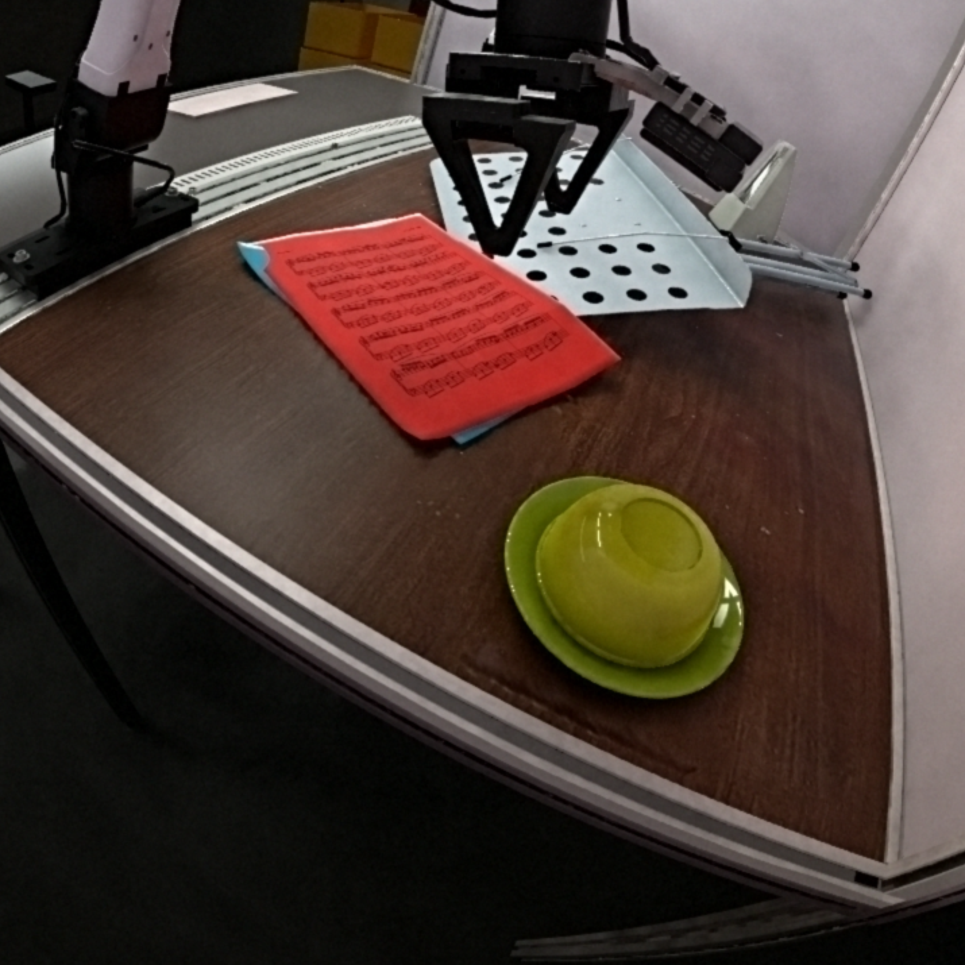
Operator: Which one is more in the foreground, the pale flat rectangle or the music stand at pixel (610, 230)?
Robot: music stand
Operator: I need the width of the yellow green bowl. [cm] Leave out the unit.
Robot: 10.8
Operator: Could you check which is nearer to the camera, the white metronome at pixel (730, 208) or the red music sheet at pixel (469, 319)?
Robot: red music sheet
